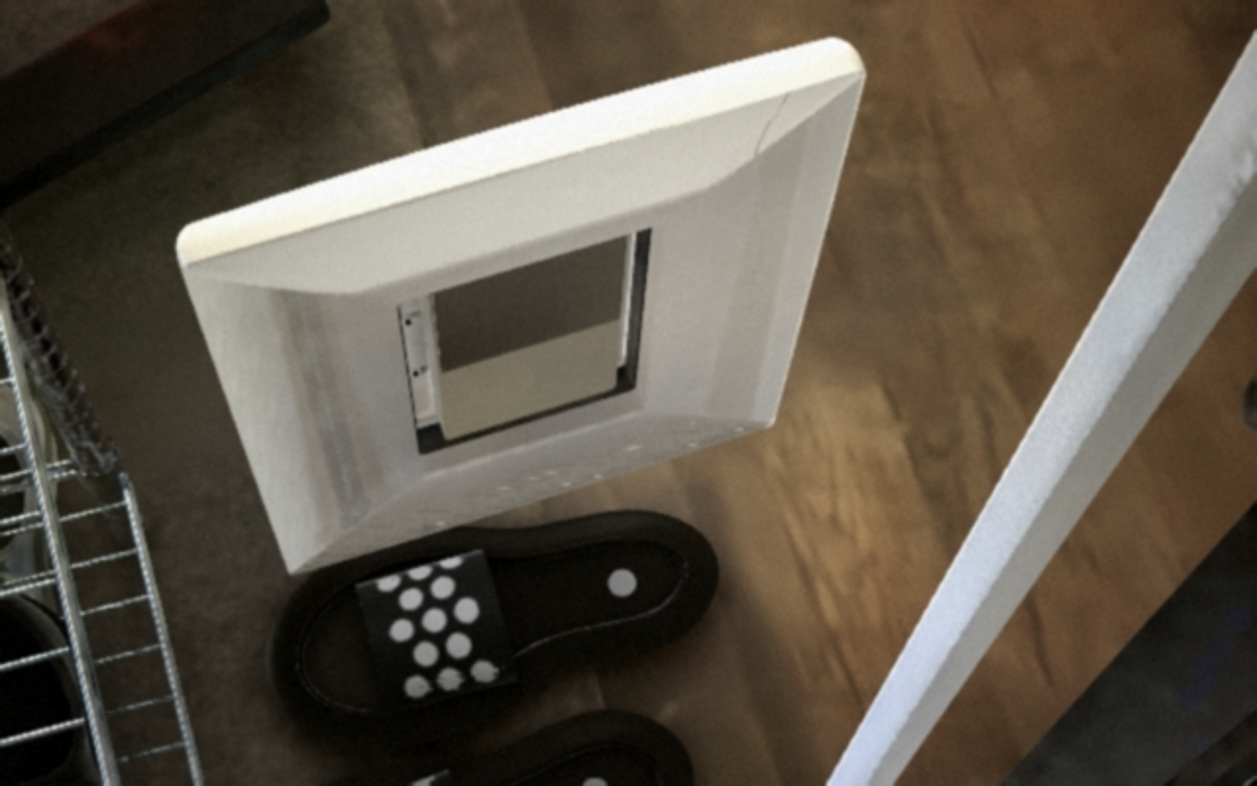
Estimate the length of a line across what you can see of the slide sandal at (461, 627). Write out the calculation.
Actual span ≈ 29.6 cm
Edge pixels: (271, 686), (714, 551)
Span in the image = √((714 − 271)² + (686 − 551)²) = 463 px
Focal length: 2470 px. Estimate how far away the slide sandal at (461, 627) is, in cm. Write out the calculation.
Depth = focal length × actual span / span in the image = 2470 × 29.6 / 463 = 157.9 cm
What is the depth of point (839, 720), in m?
1.594
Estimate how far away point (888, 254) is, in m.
1.707
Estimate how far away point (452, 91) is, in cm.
173.8
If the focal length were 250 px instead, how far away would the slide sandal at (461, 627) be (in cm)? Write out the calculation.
Depth = focal length × actual span / span in the image = 250 × 29.6 / 463 = 16.0 cm
